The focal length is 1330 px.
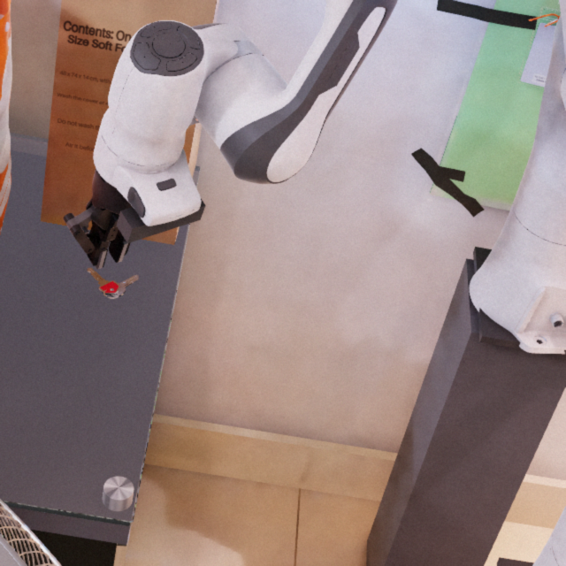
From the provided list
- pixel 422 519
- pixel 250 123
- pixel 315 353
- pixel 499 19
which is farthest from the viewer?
pixel 315 353

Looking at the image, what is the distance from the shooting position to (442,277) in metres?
1.898

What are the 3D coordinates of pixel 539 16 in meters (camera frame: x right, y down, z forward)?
(0.311, -0.322, 1.611)

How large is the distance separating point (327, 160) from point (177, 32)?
51.5 centimetres

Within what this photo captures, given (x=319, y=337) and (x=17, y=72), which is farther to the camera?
(x=319, y=337)

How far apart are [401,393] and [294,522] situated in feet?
0.930

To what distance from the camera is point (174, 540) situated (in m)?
2.076

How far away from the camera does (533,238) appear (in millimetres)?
1563

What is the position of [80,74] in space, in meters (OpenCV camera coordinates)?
(-0.226, -0.233, 1.491)

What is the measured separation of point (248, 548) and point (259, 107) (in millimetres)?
973

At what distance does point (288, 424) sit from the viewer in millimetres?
2120

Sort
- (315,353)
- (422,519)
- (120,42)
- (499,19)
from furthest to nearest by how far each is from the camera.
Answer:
(315,353), (422,519), (499,19), (120,42)

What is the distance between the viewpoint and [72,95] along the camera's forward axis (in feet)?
4.955

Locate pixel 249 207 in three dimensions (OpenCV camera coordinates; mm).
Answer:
(-46, -104, 1835)

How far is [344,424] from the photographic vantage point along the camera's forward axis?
211.1 cm

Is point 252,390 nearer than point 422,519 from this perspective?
No

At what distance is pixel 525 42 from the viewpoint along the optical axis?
163.5cm

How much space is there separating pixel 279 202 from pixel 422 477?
0.423m

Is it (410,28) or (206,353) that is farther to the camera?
(206,353)

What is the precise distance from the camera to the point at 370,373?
2034 mm

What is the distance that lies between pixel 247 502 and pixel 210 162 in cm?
63.7

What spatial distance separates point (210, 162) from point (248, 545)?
652 millimetres

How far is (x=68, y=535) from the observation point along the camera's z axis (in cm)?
133.6
